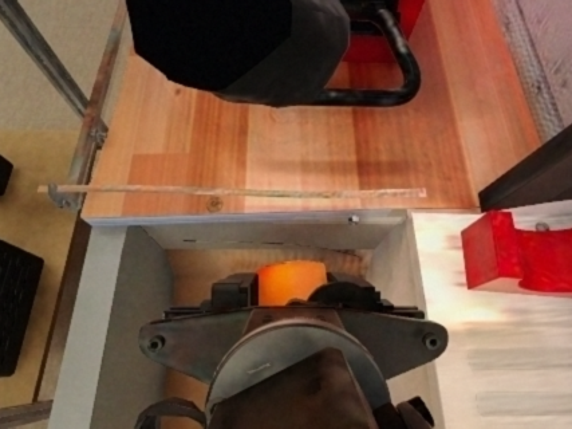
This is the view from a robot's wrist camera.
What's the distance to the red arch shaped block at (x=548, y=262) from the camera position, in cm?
16.6 cm

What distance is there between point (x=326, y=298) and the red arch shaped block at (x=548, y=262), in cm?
11.6 cm

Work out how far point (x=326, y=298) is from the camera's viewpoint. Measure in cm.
12.6 cm

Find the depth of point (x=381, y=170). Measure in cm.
19.5 cm

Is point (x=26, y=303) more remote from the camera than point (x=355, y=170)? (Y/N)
Y

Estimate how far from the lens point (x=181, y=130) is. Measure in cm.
20.1 cm

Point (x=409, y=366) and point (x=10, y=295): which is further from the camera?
point (x=10, y=295)

